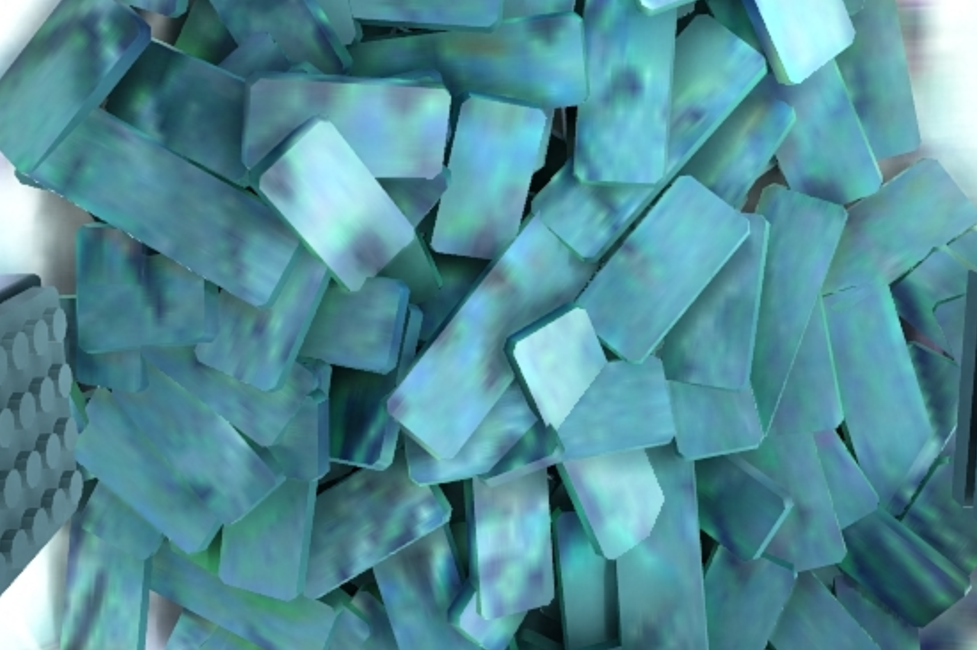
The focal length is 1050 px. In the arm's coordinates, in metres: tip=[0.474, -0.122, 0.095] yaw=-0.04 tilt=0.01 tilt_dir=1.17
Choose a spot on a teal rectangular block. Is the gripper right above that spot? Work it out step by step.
Teal rectangular block: pixel (285, 6)
Spot straight below the gripper: (502, 299)
Gap right in the image ~ -0.026 m
Gap up in the image ~ 0.037 m
Image right, in the arm's axes = (cos(yaw), sin(yaw)) = (cos(-0.04), sin(-0.04)) = (0.999, -0.040)
Image up, in the arm's axes = (-sin(yaw), cos(yaw)) = (0.040, 0.999)
Move = gap right * image right + gap up * image up = -0.026 * (0.999, -0.040) + 0.037 * (0.040, 0.999) = (-0.024, 0.038) m
Target = tip + move = (0.474, -0.122) + (-0.024, 0.038) = (0.450, -0.084) m
Distance to move = sqrt((-0.024)**2 + 0.038**2) = 0.045 m
Lined up (within 0.02 m)? 0.045 >= 0.02, so no
